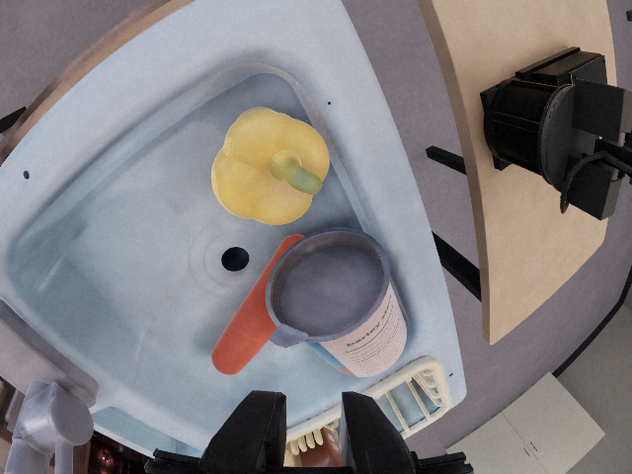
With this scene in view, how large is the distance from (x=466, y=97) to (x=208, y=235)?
25.0cm

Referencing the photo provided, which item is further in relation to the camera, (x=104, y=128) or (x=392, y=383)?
(x=392, y=383)

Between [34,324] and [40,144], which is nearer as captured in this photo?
[40,144]

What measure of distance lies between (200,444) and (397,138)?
245 mm

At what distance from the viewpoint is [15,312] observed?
0.105 meters

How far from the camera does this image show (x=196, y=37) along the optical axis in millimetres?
87

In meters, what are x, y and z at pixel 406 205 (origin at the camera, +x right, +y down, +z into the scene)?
(0.043, -0.015, 0.144)

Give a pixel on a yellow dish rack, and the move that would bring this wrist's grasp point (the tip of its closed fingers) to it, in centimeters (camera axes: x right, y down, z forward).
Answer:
(418, 368), offset (7.3, 2.3, 8.8)

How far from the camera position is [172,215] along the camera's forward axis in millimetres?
168

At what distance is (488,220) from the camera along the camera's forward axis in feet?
1.076

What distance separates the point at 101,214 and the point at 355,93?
0.501 feet

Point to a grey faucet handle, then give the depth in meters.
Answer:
(70, 423), 0.092 meters

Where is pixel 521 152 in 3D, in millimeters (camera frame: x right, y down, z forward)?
(184, -75, 232)

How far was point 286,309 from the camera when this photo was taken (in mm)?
164

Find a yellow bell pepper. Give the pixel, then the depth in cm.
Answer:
(248,167), 11.8 cm

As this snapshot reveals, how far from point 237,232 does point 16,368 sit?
0.164 metres

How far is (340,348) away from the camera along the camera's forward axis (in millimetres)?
148

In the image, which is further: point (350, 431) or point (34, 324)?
point (34, 324)

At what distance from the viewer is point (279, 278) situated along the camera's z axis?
17.3 centimetres

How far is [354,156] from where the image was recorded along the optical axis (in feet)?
0.412
